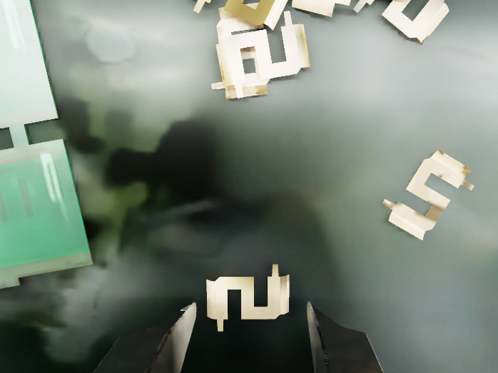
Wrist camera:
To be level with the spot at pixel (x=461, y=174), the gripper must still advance 0.2in.
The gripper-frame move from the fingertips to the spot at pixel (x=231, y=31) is 0.3in left, 3.6in up and 0.2in forward.
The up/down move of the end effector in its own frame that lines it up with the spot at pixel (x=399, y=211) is 1.3in up.
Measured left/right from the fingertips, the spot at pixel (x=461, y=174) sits 2.8in right.
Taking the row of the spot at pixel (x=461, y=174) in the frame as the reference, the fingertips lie below it.
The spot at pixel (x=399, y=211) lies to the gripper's right.
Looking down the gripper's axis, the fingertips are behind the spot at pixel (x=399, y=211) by 0.2in.
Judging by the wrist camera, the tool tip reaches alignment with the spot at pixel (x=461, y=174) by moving up.
